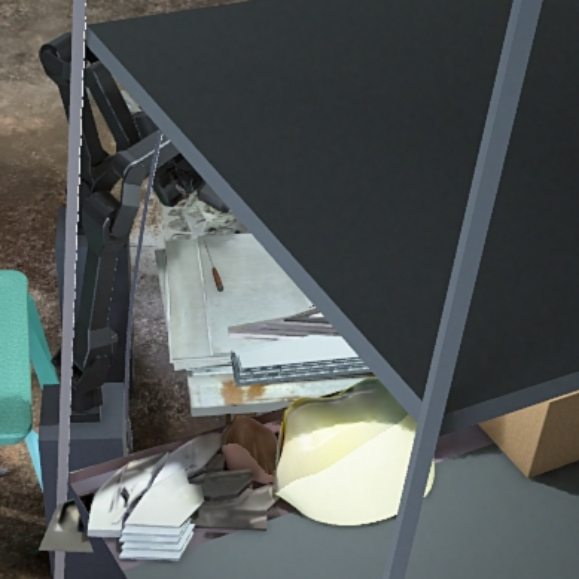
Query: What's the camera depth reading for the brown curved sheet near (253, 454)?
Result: The brown curved sheet near (253, 454) sits about 219 centimeters away.
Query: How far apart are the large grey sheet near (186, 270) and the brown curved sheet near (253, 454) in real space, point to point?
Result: roughly 66 centimeters
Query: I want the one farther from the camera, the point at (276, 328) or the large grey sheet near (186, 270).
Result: It would be the large grey sheet near (186, 270).
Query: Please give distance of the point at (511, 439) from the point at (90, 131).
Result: About 104 centimeters apart.
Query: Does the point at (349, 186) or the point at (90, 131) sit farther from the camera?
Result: The point at (90, 131).
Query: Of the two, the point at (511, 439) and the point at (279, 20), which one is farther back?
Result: It would be the point at (511, 439).
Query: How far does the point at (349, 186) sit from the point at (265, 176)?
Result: Roughly 8 centimeters in a straight line.
